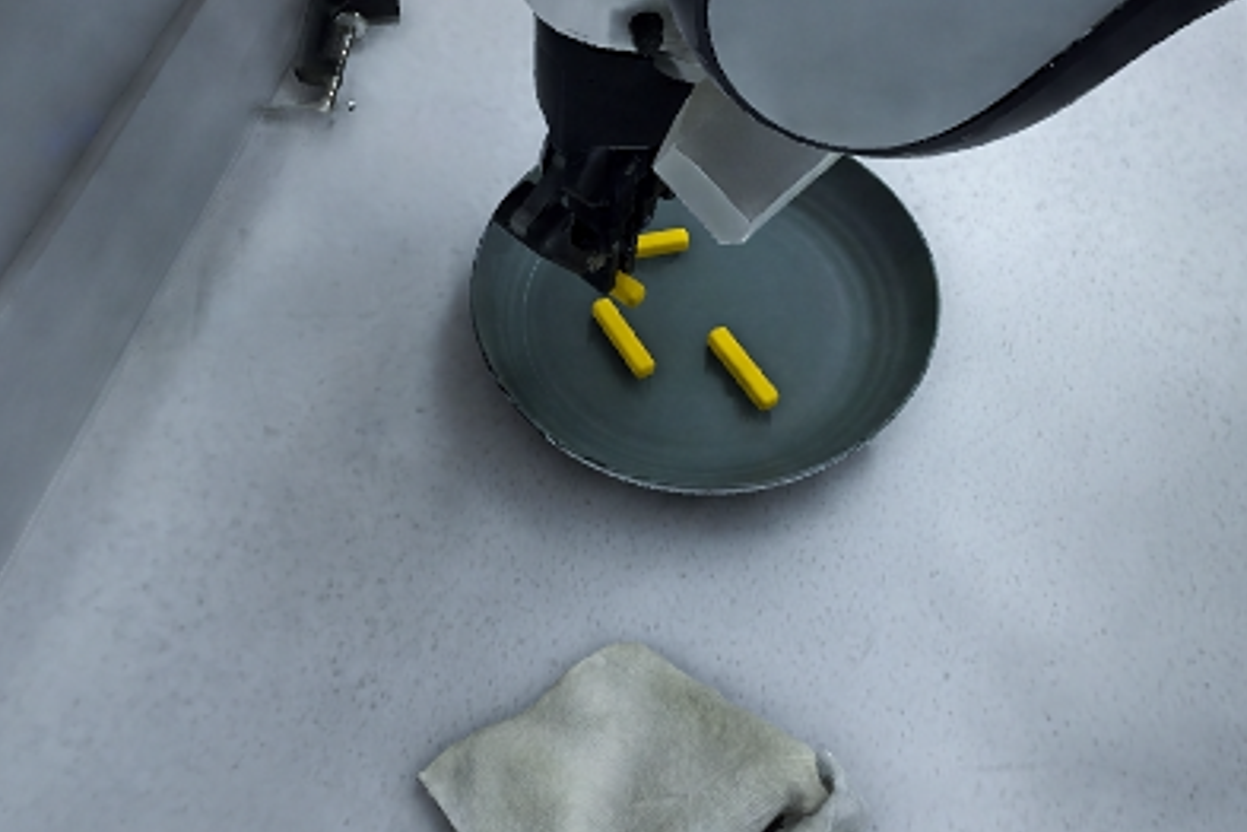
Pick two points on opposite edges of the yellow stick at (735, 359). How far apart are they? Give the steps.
Physical size ≈ 5.3 cm
Opposite edges: (712, 330), (772, 406)
Size in pixels = √((772 - 712)² + (406 - 330)²) = 97 px
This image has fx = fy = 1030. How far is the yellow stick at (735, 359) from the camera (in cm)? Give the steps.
Depth = focal length × physical size / size in pixels = 1030 × 5.3 / 97 = 56.3 cm
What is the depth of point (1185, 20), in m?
0.189
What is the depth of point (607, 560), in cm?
51.9
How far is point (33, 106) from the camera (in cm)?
52.5
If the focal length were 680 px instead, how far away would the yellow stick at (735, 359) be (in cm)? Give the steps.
Depth = focal length × physical size / size in pixels = 680 × 5.3 / 97 = 37.2 cm
